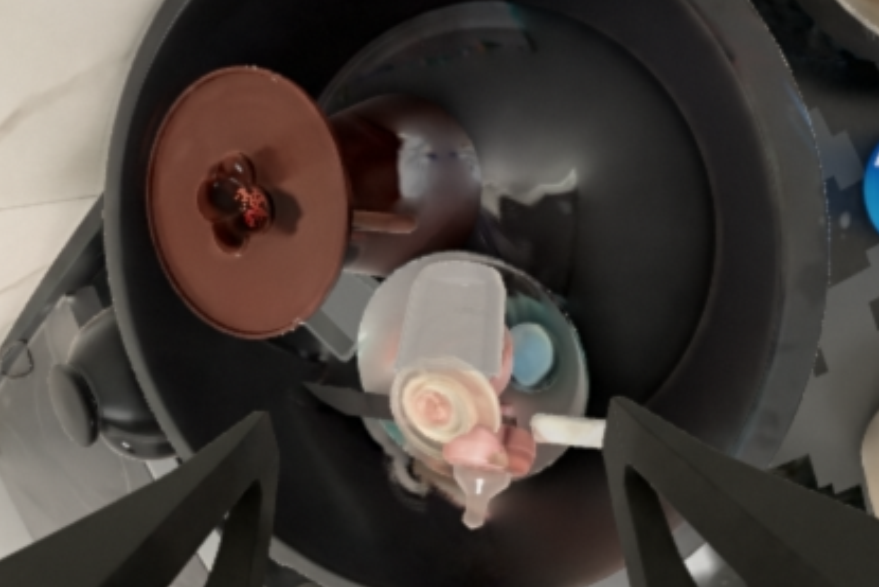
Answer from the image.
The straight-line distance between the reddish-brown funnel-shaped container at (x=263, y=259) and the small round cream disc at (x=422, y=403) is 0.13 m.
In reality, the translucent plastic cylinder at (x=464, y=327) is 0.06 m wide.
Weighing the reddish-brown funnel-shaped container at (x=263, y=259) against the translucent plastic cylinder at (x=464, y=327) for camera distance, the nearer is the reddish-brown funnel-shaped container.
